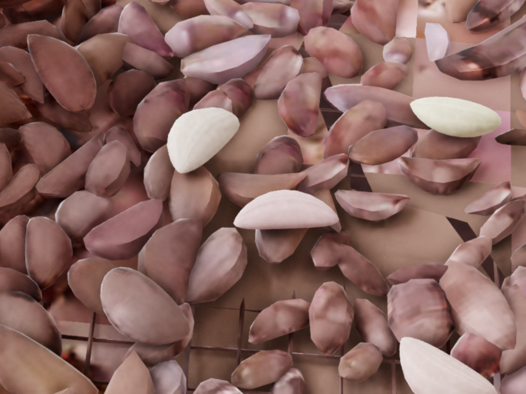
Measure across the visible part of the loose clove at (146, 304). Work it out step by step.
Real size ≈ 1.4 cm
Opposite edges: (119, 332), (162, 289)
Size in the image = sqrt((162 - 119)^2 + (332 - 289)^2) = 61 px
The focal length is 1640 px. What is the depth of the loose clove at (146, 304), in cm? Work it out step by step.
Distance from the camera = focal length * real size / size in the image = 1640 * 1.4 / 61 = 37.6 cm
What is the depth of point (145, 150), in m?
0.414
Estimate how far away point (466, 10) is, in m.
0.447
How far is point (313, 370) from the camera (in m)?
0.378
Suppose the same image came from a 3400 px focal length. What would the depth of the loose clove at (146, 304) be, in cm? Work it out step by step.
Distance from the camera = focal length * real size / size in the image = 3400 * 1.4 / 61 = 78.0 cm
